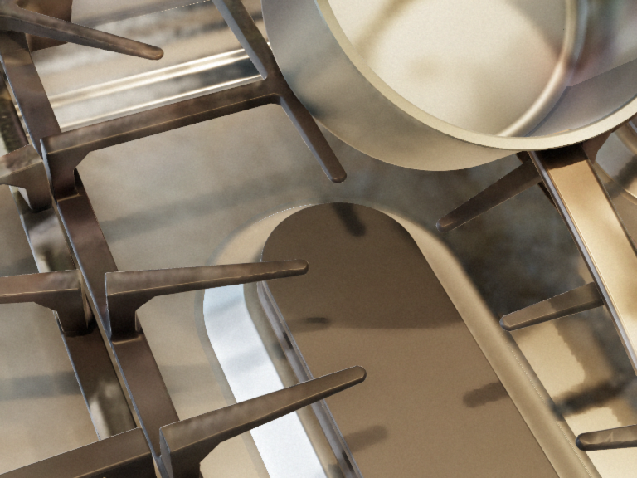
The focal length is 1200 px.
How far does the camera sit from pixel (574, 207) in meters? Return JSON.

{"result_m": 0.441}

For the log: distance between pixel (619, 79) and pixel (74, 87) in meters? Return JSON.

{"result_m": 0.277}

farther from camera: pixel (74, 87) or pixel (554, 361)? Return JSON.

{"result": "pixel (74, 87)"}

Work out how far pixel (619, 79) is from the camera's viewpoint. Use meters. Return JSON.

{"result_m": 0.490}

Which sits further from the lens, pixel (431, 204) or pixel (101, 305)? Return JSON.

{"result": "pixel (431, 204)"}

